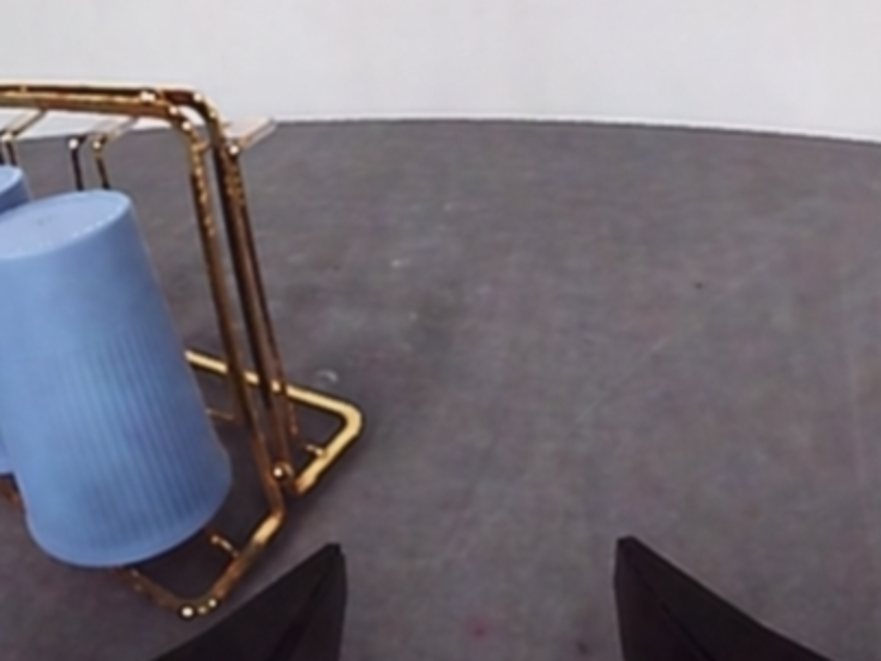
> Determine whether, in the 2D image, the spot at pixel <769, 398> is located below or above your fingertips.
Above
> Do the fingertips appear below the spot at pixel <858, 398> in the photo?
Yes
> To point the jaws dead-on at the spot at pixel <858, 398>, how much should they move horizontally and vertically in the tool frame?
Right: 0.193 meters / down: 0.054 meters
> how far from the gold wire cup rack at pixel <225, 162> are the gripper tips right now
Roughly 0.156 meters
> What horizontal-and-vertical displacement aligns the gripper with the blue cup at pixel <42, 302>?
Left: 0.124 meters / up: 0.030 meters
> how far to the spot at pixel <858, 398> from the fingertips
Roughly 0.288 meters
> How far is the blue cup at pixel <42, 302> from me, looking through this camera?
Roughly 0.185 meters
